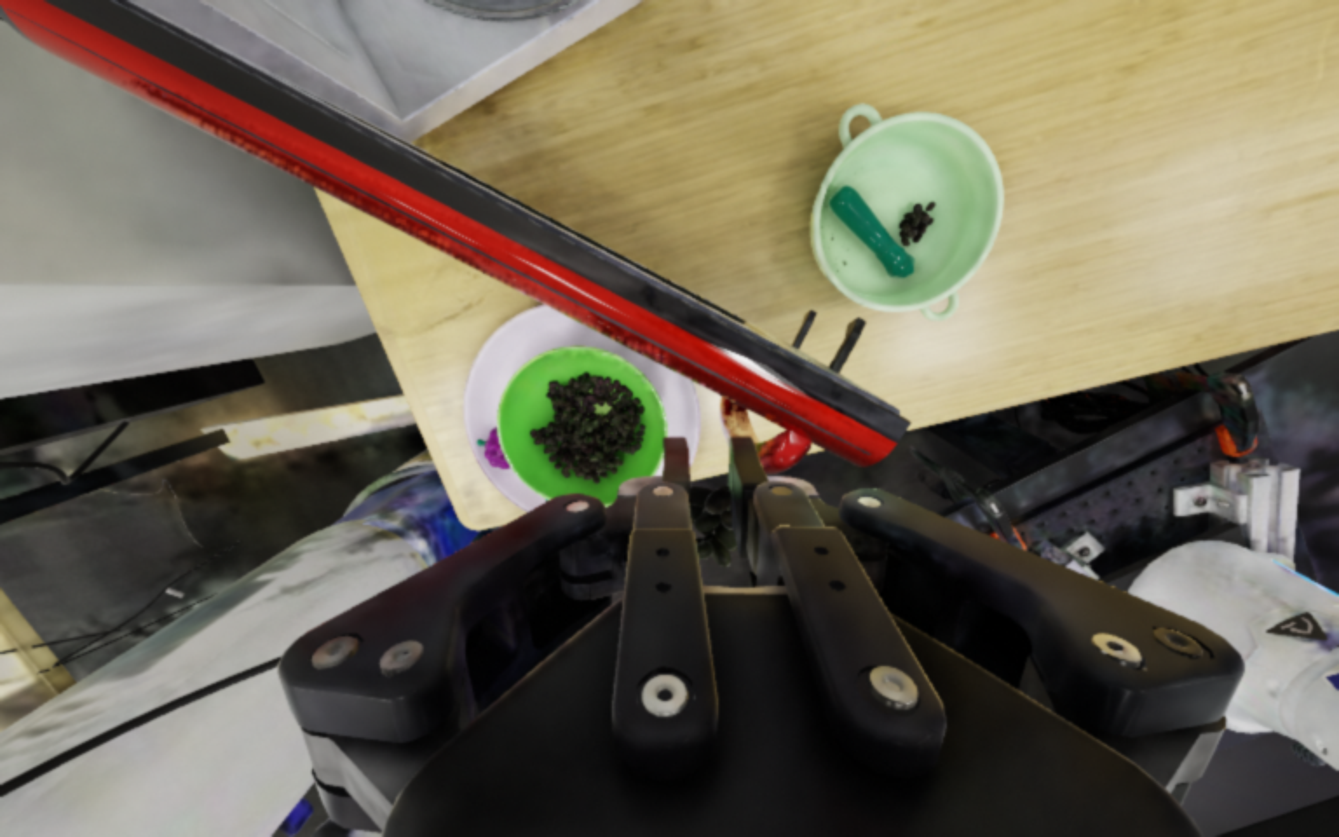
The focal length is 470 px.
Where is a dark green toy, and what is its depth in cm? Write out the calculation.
Pixel: (853, 204)
Opposite edges: (836, 191), (910, 275)
Size in the image = √((910 - 836)² + (275 - 191)²) = 112 px
Physical size ≈ 10.4 cm
Depth = focal length × physical size / size in the image = 470 × 10.4 / 112 = 43.6 cm
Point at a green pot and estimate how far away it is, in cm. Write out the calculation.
Pixel: (900, 182)
Opposite edges: (821, 184), (995, 239)
Size in the image = √((995 - 821)² + (239 - 184)²) = 182 px
Physical size ≈ 15.7 cm
Depth = focal length × physical size / size in the image = 470 × 15.7 / 182 = 40.5 cm
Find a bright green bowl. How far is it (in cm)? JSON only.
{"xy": [516, 400], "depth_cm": 45.4}
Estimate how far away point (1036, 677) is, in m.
0.071
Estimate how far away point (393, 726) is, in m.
0.059
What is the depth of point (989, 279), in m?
0.462
